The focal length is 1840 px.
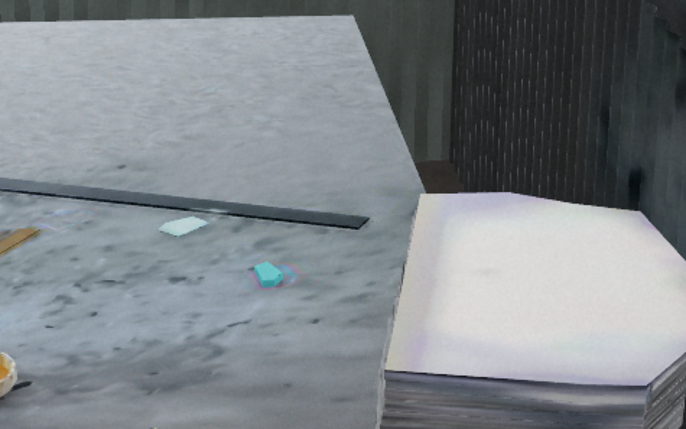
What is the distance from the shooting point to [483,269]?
175.1cm

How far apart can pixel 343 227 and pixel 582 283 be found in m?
0.669

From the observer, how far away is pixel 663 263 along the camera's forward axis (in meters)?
1.768

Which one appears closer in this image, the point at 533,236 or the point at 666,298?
the point at 666,298

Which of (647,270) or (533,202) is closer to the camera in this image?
(647,270)

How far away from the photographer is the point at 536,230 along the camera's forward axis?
1.841m

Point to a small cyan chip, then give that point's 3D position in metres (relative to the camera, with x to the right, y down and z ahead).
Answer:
[267, 270], at (-0.090, 0.067, 2.199)

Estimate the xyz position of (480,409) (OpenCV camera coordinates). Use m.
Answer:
(0.116, 0.165, 1.553)

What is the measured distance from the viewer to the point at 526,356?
5.188 ft

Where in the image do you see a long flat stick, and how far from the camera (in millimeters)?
(7, 240), 2297 millimeters

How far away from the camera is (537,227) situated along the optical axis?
6.062ft

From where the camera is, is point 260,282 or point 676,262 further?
point 260,282

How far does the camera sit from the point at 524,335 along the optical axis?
1.618 meters

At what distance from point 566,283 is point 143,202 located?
0.841 metres

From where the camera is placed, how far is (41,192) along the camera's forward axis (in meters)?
2.444

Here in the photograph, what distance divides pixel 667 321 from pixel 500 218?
272 millimetres

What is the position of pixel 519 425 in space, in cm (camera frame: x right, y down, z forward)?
(14.9, 17.8, 155.3)

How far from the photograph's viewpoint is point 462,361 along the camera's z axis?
5.151 feet

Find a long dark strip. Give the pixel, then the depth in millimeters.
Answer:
(19, 188), 2457 millimeters

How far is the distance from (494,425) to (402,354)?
0.100 metres
